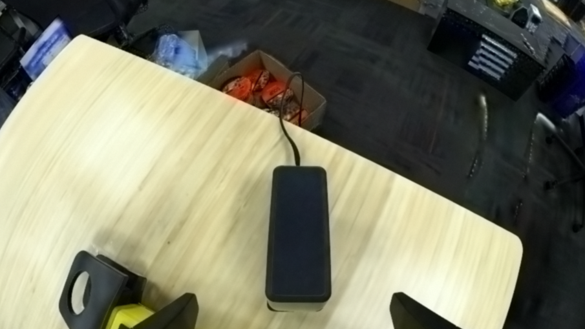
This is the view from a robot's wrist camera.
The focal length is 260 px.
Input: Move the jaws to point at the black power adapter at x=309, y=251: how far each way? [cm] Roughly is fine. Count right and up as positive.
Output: +1, +2
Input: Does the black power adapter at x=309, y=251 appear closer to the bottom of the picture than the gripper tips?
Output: no
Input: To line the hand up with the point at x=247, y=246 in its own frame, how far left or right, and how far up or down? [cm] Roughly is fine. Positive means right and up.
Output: -3, -2
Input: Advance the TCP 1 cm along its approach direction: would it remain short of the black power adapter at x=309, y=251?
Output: yes
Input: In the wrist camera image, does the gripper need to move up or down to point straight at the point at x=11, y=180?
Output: up
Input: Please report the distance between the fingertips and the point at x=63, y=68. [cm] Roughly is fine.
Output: 43
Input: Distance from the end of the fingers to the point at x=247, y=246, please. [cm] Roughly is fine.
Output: 9
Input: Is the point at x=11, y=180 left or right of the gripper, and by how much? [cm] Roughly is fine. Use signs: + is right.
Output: -36
